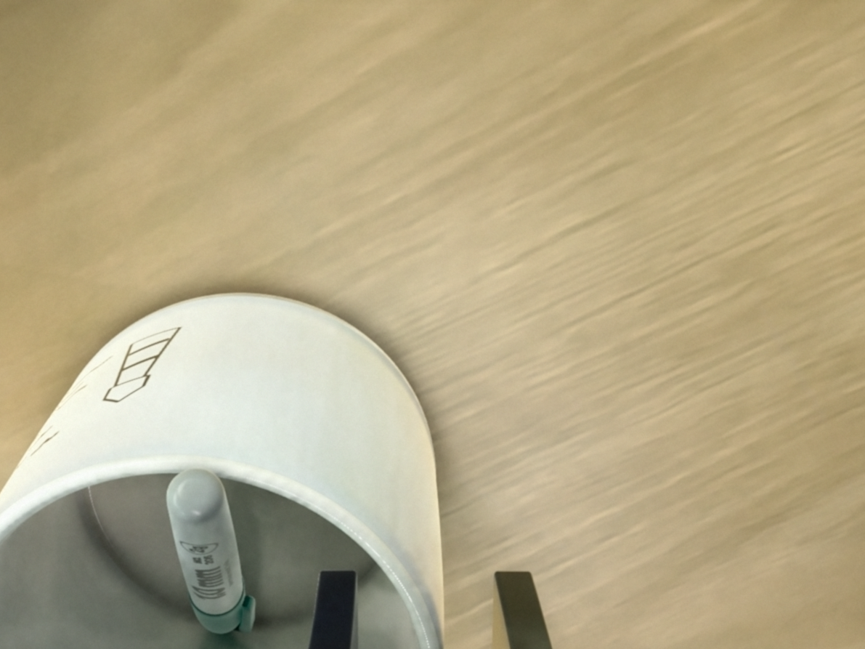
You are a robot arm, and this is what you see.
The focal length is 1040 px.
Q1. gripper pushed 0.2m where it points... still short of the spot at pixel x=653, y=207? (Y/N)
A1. N

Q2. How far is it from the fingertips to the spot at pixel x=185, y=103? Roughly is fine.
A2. 0.14m

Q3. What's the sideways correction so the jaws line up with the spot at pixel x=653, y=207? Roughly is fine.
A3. 0.06m to the right

